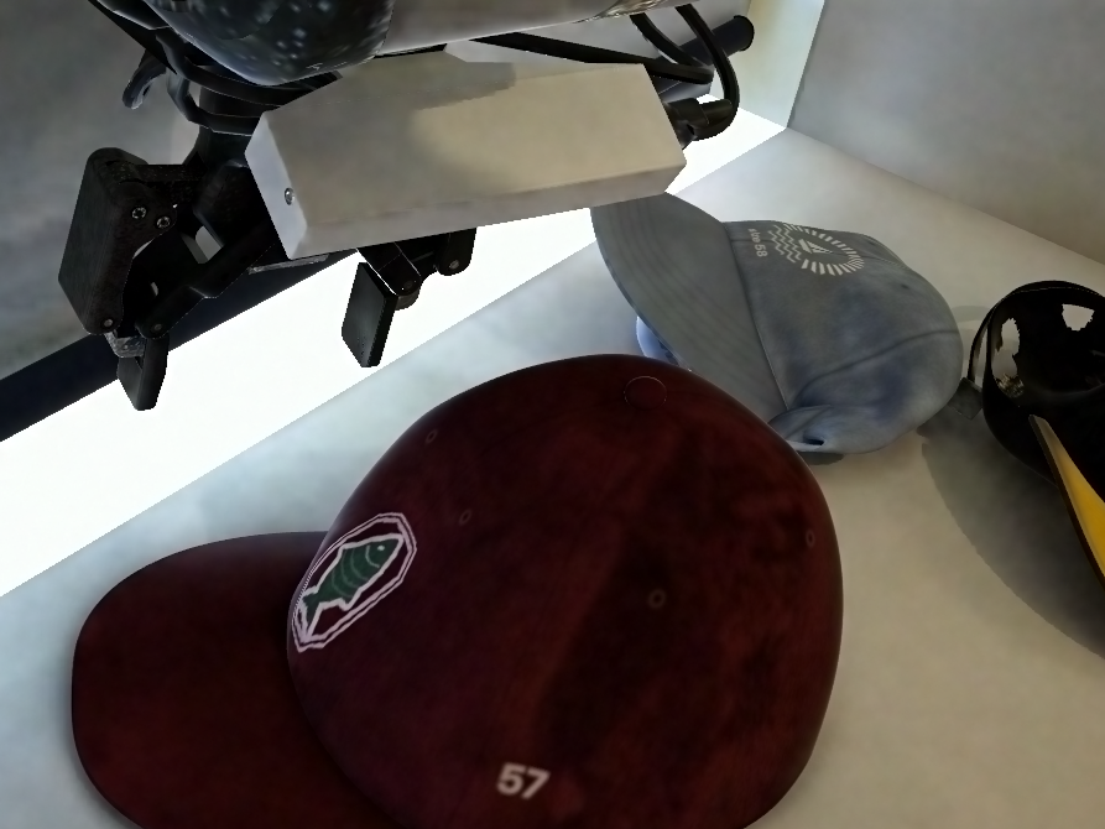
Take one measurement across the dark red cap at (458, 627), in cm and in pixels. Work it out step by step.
Actual span: about 27.6 cm
Edge pixels: (71, 669), (842, 587)
Span in the image = sqrt((842 - 71)^2 + (669 - 587)^2) = 775 px
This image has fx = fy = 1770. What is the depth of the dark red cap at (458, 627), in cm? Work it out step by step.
Depth = focal length * actual span / span in the image = 1770 * 27.6 / 775 = 63.0 cm
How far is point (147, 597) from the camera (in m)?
0.665
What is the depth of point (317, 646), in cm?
61.5
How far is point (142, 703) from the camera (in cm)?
61.7
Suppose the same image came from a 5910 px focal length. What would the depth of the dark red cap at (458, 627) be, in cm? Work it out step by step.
Depth = focal length * actual span / span in the image = 5910 * 27.6 / 775 = 210.5 cm
